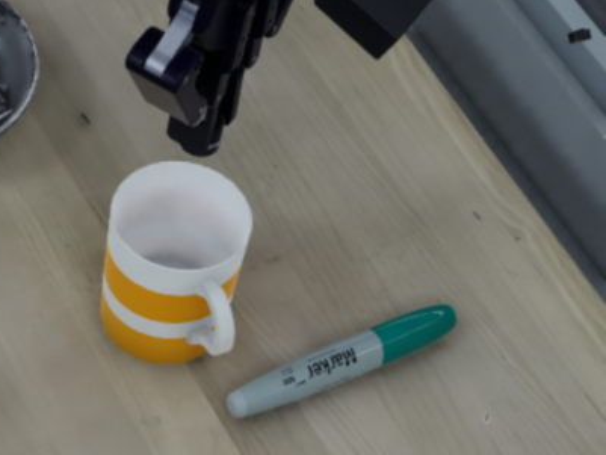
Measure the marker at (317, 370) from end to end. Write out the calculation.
Physical size ≈ 9.0 cm
Endpoints: (228, 407), (382, 344)
Size in pixels = √((382 − 228)² + (407 − 344)²) = 166 px
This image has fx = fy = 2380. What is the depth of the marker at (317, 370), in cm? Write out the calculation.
Depth = focal length × physical size / size in pixels = 2380 × 9.0 / 166 = 129.0 cm
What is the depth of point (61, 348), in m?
1.234
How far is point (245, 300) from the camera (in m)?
1.271
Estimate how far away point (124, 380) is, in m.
1.226
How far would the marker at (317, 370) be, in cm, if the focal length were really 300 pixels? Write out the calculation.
Depth = focal length × physical size / size in pixels = 300 × 9.0 / 166 = 16.3 cm
